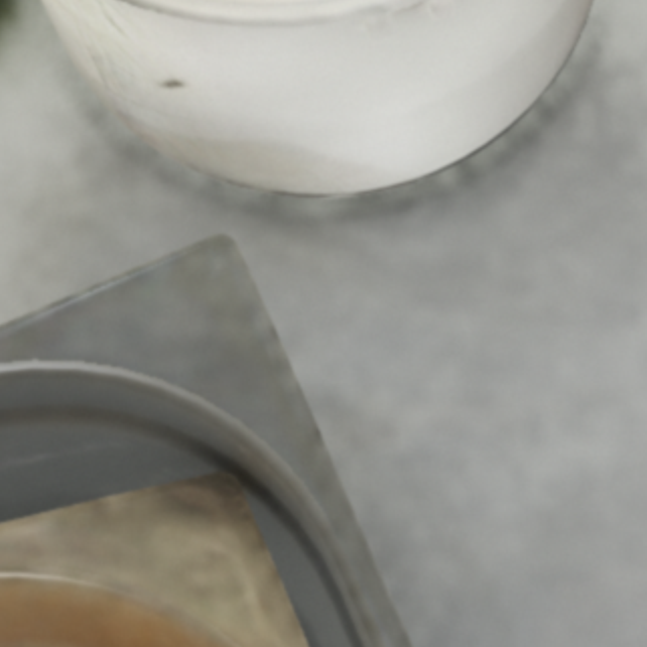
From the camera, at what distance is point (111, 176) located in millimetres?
987

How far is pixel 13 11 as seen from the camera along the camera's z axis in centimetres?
100.2

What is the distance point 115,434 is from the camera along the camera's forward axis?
0.897 meters

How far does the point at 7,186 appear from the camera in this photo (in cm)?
98.7

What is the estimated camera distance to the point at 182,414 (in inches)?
34.33

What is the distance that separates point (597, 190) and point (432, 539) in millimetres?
109

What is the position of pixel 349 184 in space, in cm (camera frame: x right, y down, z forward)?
(0.7, -3.8, 96.6)

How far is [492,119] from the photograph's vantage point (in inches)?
37.78

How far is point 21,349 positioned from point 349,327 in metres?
0.129

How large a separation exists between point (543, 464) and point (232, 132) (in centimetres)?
12.5

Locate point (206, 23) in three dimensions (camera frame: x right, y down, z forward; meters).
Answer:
(-0.027, -0.070, 0.824)

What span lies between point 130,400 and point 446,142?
0.130 m

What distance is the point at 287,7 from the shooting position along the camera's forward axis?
0.820 m

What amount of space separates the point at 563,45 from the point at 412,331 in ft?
0.290

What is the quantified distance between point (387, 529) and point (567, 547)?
4.9 centimetres

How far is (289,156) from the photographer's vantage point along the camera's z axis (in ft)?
3.084

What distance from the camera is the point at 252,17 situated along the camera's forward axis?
0.822 m

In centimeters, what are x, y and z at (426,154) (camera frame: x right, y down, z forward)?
(2.8, -4.6, 95.7)
